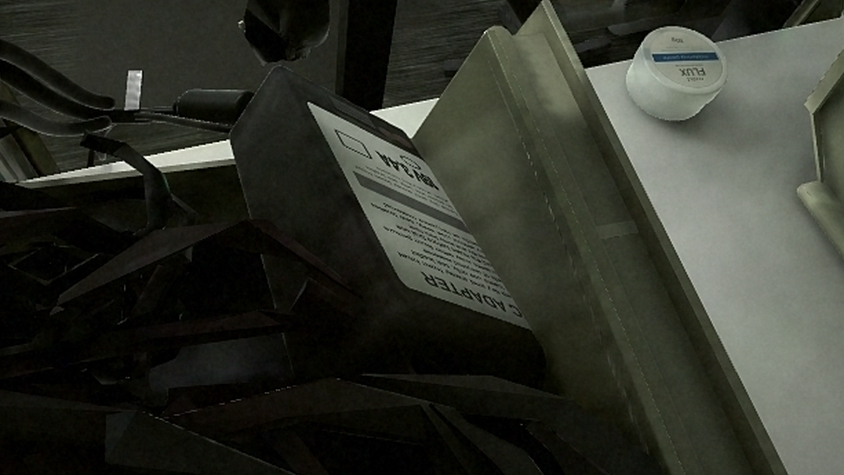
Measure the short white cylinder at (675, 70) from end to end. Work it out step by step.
True size ≈ 6.4 cm
Endpoints: (640, 107), (708, 38)
Apparent size = √((708 − 640)² + (107 − 38)²) = 97 px
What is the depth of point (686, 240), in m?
0.343
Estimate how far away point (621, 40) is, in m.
2.048
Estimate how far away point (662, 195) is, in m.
0.358
